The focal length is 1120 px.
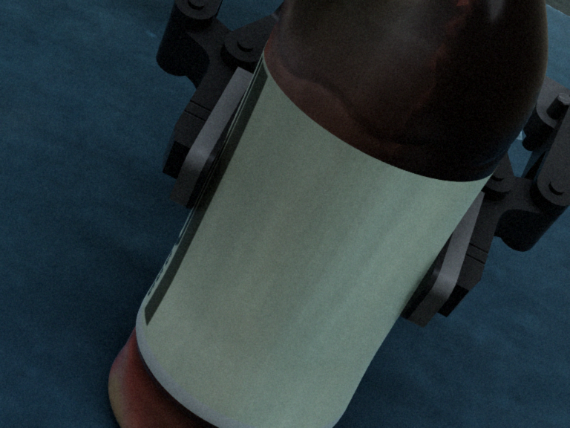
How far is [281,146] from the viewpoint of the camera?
0.266 metres

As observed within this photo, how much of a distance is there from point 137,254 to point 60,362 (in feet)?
0.224

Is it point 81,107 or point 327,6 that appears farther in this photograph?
point 81,107

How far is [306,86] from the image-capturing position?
25.8 centimetres

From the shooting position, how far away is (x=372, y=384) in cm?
39.1

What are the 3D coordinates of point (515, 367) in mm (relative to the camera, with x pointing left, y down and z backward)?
(-90, 60, -439)

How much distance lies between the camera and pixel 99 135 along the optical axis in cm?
44.5

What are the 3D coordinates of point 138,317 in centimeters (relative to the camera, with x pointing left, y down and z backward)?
(4.2, 3.0, -32.0)

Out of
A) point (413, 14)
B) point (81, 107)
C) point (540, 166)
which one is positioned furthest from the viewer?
point (81, 107)

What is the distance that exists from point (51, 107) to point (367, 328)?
206 millimetres

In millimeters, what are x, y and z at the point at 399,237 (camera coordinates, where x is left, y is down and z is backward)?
(-28, 6, -271)

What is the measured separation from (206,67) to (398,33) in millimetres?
84

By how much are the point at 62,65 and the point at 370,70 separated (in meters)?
0.258

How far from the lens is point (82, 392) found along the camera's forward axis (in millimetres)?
328

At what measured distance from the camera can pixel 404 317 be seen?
0.988 ft

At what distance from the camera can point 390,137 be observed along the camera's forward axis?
9.98 inches

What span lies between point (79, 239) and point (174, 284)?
0.306 feet

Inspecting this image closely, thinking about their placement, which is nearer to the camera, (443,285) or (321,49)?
(321,49)

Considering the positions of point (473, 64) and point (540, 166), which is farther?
point (540, 166)

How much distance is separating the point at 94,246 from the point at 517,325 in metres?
0.183

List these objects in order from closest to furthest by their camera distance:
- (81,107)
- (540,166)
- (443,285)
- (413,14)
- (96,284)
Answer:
(413,14), (443,285), (540,166), (96,284), (81,107)

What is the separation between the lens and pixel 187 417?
30.6cm

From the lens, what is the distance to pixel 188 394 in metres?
0.301
